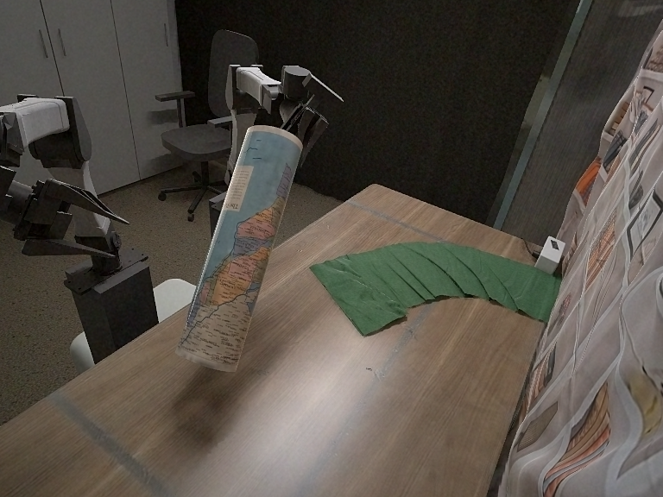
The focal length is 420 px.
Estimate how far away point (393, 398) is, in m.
0.852
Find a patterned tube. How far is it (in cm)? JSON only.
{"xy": [243, 219], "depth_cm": 75.4}
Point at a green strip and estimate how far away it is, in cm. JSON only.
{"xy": [369, 302], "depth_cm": 107.5}
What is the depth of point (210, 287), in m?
0.730
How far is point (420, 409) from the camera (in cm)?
83.7
